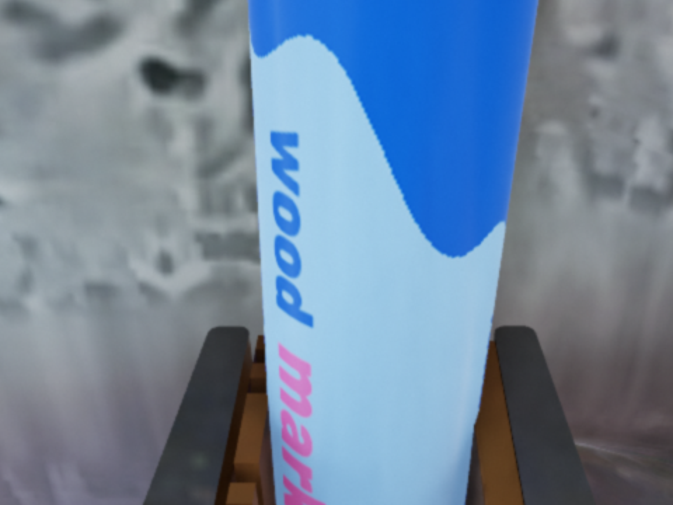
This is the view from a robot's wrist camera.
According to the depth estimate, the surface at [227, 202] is 92mm from the camera.
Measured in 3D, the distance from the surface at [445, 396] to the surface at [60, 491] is 75mm.
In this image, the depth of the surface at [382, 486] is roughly 67mm.
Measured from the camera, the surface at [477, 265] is 58mm away.
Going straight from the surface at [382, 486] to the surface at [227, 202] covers 39mm.
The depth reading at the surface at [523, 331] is 79mm.
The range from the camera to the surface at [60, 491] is 118mm.
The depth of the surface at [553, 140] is 100mm.
